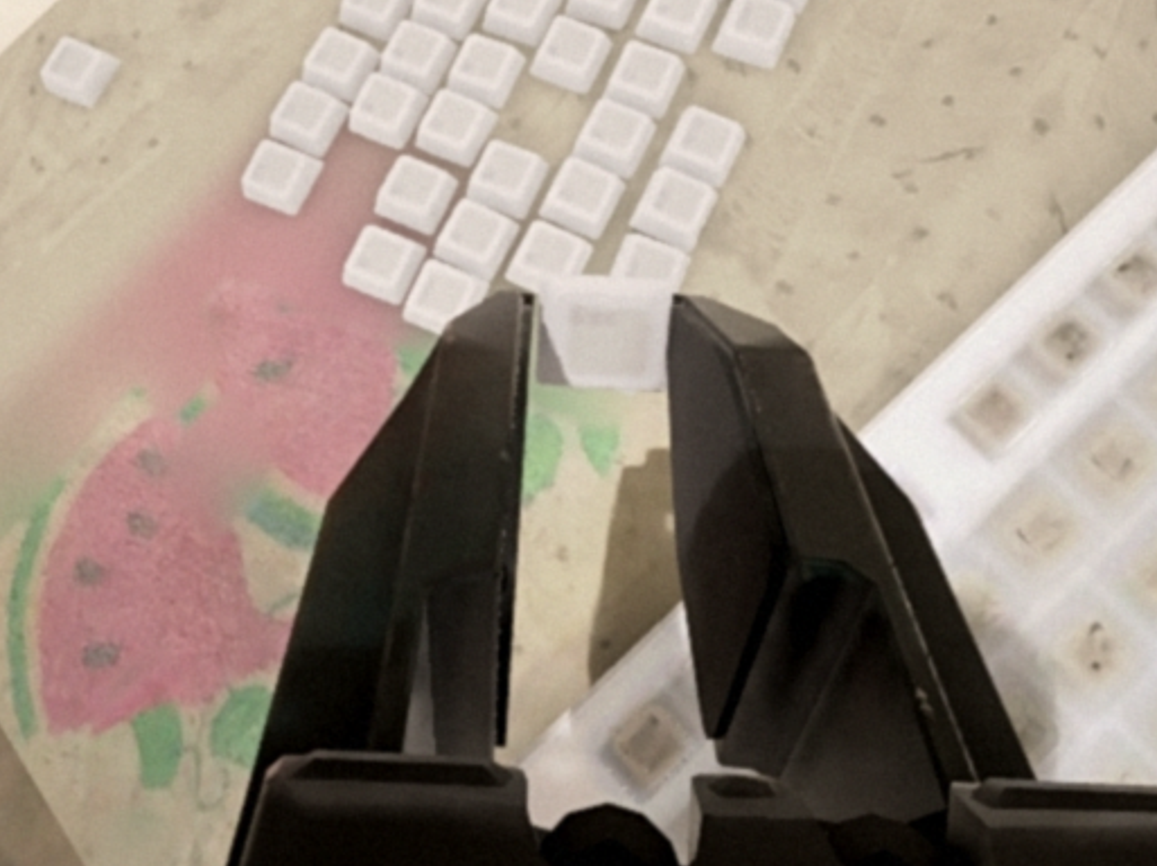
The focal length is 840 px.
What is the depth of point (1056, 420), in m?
0.153
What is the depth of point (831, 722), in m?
0.062
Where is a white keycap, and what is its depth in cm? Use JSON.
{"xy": [596, 321], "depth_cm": 10.4}
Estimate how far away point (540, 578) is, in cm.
17.9
